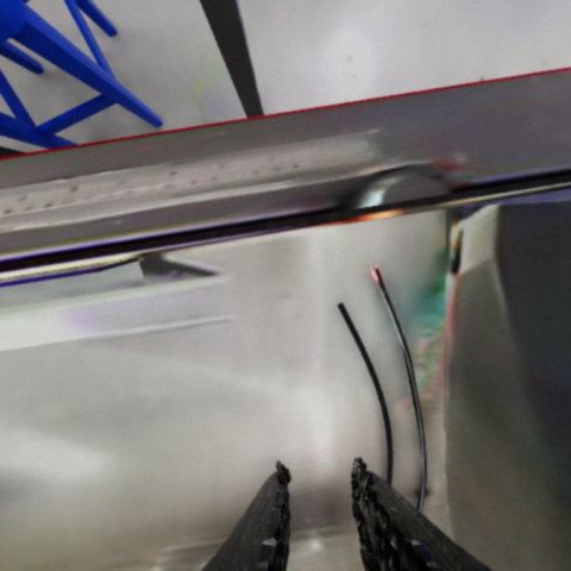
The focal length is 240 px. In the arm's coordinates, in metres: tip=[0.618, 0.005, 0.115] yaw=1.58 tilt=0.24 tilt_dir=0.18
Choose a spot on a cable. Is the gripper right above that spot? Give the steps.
Cable: at (411, 370)
Where the gripper would land: (305, 361)
Offset right in the picture ≈ 0.056 m
Offset up in the picture ≈ -0.004 m
Picture right, in the arm's axes = (cos(yaw), sin(yaw)) = (cos(1.58), sin(1.58)) = (-0.009, 1.000)
Picture up, in the arm's axes = (-sin(yaw), cos(yaw)) = (-1.000, -0.009)
Move = offset right * picture right + offset up * picture up = 0.056 * (-0.009, 1.000) + (-0.004) * (-1.000, -0.009) = (0.003, 0.056) m
Target = tip + move = (0.618, 0.005) + (0.003, 0.056) = (0.621, 0.061) m
Length of the move = sqrt(0.003^2 + 0.056^2) = 0.056 m
Lined up (within 0.02 m)? 0.056 >= 0.02, so no
